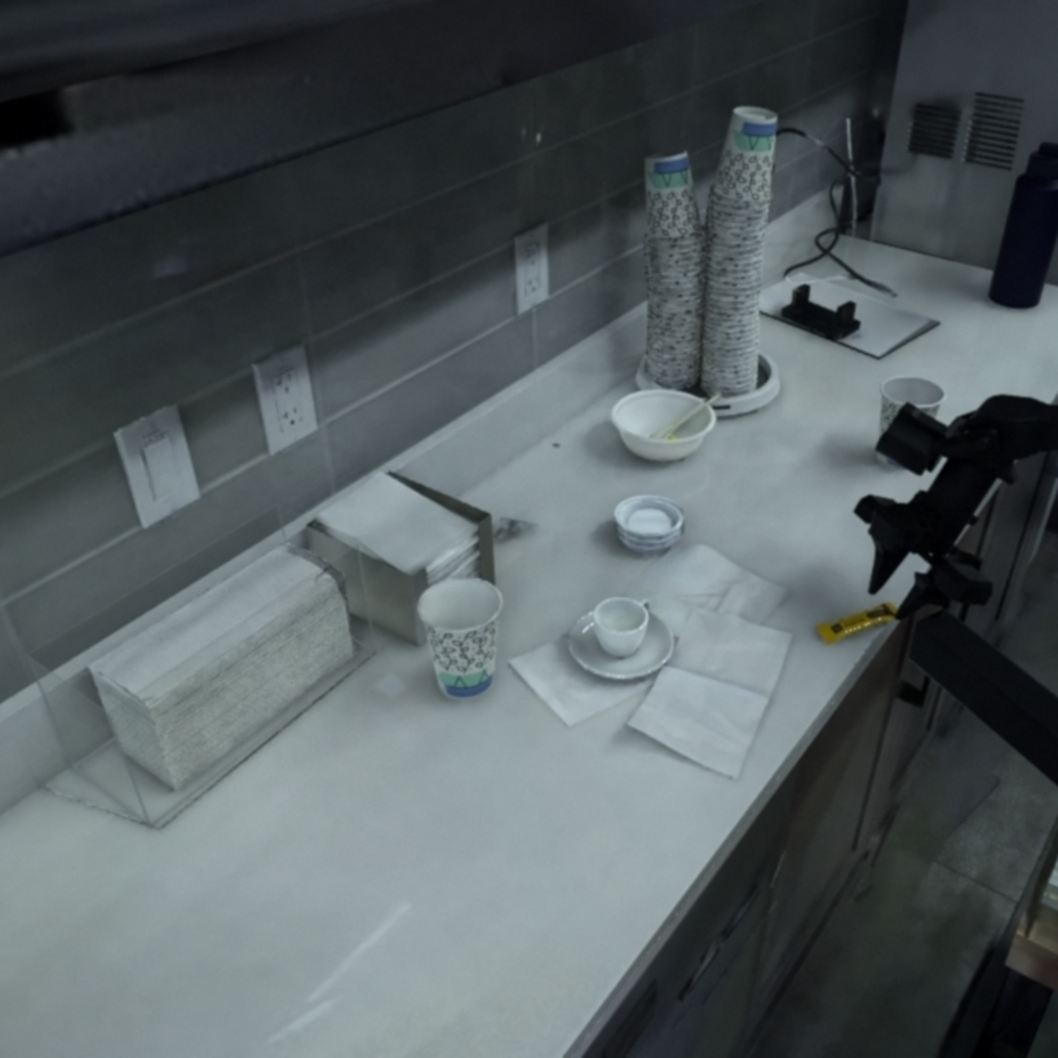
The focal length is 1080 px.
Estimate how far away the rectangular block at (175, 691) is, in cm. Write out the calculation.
True size ≈ 33.9 cm
Edges: (67, 757), (363, 579)
Size in pixels = √((363 − 67)² + (757 − 579)²) = 345 px
Distance = focal length × true size / size in pixels = 1080 × 33.9 / 345 = 106.1 cm
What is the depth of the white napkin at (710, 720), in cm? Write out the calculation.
True size ≈ 12.3 cm
Edges: (647, 695), (753, 737)
Size in pixels = √((753 − 647)² + (737 − 695)²) = 114 px
Distance = focal length × true size / size in pixels = 1080 × 12.3 / 114 = 116.5 cm
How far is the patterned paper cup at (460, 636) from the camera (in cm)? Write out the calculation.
True size ≈ 13.6 cm
Edges: (460, 577), (460, 701)
Size in pixels = 701 − 577 = 124 px
Distance = focal length × true size / size in pixels = 1080 × 13.6 / 124 = 118.5 cm
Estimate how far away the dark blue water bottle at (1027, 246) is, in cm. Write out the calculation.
True size ≈ 29.1 cm
Edges: (1012, 308), (1053, 143)
Size in pixels = √((1053 − 1012)² + (308 − 143)²) = 170 px
Distance = focal length × true size / size in pixels = 1080 × 29.1 / 170 = 184.9 cm
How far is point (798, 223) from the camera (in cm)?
211.8
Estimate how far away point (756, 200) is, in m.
1.508
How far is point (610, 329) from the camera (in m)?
1.690
